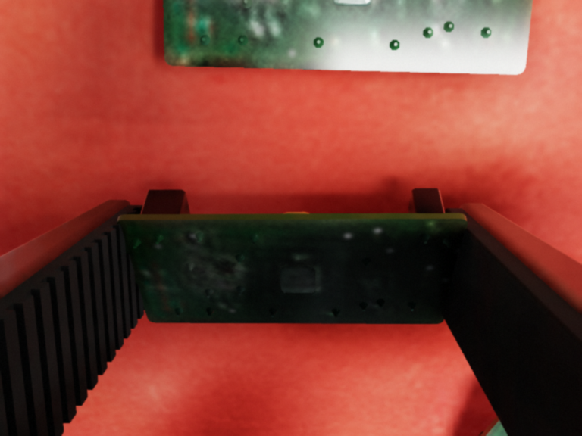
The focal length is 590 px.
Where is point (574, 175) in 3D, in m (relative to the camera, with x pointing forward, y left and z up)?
(0.119, -0.057, 0.009)

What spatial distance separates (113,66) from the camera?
0.11 meters

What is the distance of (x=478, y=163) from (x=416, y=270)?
3.0 cm

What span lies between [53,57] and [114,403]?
0.09 m

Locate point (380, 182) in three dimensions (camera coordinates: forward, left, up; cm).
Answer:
(12.2, -1.8, 0.7)

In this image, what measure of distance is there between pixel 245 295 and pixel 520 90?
0.07m

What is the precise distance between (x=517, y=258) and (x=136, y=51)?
7.7 centimetres

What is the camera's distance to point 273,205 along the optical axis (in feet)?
0.41

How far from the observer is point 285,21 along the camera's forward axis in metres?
0.09

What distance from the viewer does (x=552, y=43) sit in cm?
10.7

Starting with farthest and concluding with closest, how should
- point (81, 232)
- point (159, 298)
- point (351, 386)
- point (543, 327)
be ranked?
point (351, 386) > point (159, 298) > point (81, 232) > point (543, 327)

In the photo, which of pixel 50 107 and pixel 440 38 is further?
pixel 50 107

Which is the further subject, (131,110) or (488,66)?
(131,110)

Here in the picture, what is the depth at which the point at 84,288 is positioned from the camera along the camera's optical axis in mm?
82

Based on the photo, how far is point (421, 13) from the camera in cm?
9.2

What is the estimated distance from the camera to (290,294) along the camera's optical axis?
0.11m

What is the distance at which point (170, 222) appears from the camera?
96mm

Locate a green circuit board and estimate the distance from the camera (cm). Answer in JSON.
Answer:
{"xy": [212, 276], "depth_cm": 10.6}
